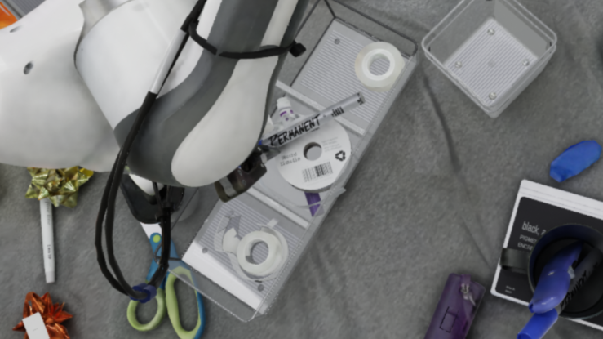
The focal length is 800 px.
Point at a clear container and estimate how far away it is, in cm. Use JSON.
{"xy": [472, 42], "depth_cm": 87.0}
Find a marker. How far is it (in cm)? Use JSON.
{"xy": [329, 112], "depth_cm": 83.3}
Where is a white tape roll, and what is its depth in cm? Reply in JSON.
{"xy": [266, 234], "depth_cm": 84.0}
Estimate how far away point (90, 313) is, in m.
0.87
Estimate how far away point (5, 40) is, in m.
0.52
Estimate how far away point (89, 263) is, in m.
0.88
